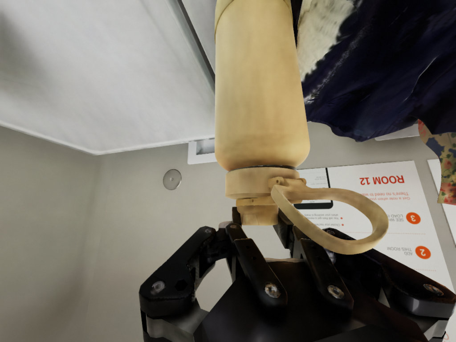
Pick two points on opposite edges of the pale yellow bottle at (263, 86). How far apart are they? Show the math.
True size ~ 8.0 cm
Edges: (215, 86), (301, 86)
Size in the image = 301 - 215 = 86 px
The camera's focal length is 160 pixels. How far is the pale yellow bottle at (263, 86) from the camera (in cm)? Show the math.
Depth = focal length * true size / size in the image = 160 * 8.0 / 86 = 14.9 cm
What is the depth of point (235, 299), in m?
0.068
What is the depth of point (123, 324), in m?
0.688
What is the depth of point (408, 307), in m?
0.068
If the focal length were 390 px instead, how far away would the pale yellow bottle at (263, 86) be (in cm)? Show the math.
Depth = focal length * true size / size in the image = 390 * 8.0 / 86 = 36.3 cm
